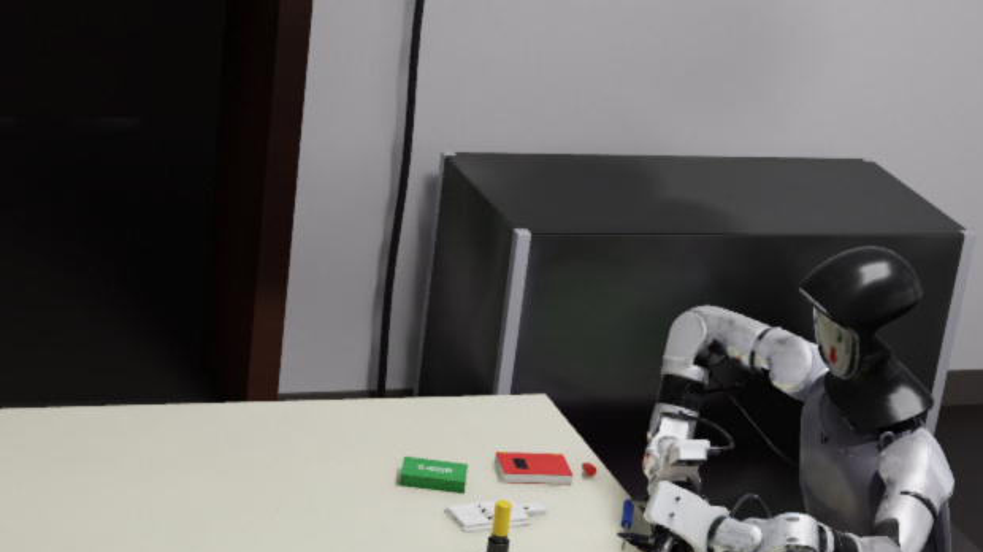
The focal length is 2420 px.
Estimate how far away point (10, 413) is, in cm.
328.5
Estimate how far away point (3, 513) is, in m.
3.019
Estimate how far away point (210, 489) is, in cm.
315.9
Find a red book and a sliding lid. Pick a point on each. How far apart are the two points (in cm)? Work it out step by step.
Red book: pixel (525, 470), depth ≈ 330.8 cm
Sliding lid: pixel (484, 521), depth ≈ 316.4 cm
Gap across the image ≈ 8.2 cm
Depth gap = 330.8 - 316.4 = 14.4 cm
Straight-line distance = √(gap across the image² + depth gap²) = √(8.2² + 14.4²) = 16.6 cm
